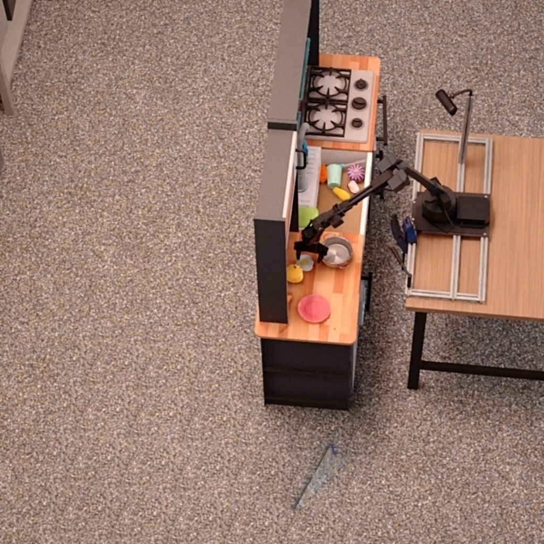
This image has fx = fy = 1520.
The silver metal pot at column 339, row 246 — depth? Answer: 15.0 feet
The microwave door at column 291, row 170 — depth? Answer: 13.5 feet
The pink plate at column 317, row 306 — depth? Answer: 14.6 feet
